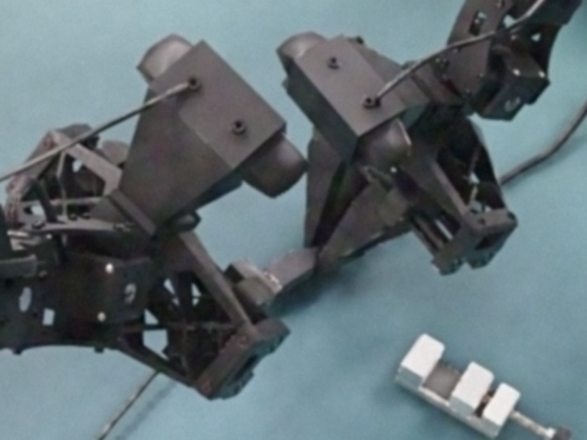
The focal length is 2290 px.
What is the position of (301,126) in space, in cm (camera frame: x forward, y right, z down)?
(139.2, 0.5, -5.7)

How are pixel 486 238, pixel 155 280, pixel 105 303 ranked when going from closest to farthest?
pixel 105 303 < pixel 155 280 < pixel 486 238

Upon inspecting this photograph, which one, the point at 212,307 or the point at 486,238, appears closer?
the point at 212,307

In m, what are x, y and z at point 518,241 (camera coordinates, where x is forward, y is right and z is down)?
(1.369, 0.135, 0.013)

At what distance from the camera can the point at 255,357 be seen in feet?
3.606

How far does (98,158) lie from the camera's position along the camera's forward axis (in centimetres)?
110.9

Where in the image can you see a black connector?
(292, 273)

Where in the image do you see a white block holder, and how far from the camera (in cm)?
(464,406), 128.1 cm

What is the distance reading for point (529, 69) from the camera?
123.0 cm

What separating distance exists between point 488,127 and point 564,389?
185mm

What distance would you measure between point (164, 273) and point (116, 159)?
0.078 meters

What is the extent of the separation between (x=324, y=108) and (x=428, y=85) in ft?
0.269

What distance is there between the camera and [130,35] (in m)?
1.411

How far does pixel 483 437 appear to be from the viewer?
1.291 metres

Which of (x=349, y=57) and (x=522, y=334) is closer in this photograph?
(x=349, y=57)

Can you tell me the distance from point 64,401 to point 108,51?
0.805 feet

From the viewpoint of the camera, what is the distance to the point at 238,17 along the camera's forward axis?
1.431m

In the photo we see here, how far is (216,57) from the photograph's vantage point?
1.040 meters

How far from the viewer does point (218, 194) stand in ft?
3.430
